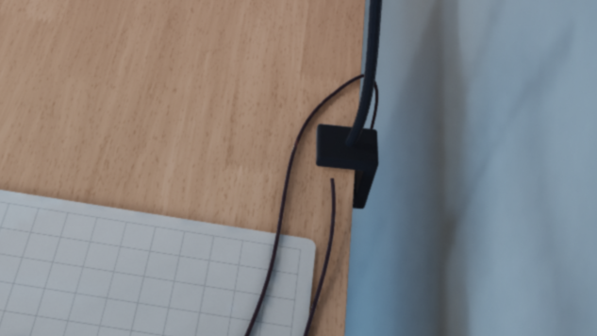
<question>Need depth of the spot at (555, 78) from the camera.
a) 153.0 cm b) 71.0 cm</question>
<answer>b</answer>
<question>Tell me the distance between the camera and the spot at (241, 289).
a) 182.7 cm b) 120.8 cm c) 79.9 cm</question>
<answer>c</answer>
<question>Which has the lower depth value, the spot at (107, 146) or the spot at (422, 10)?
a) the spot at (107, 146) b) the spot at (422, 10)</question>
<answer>a</answer>
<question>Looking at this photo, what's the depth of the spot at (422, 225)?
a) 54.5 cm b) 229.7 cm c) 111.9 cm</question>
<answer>c</answer>
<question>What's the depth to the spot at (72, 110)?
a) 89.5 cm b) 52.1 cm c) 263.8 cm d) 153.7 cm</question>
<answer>a</answer>
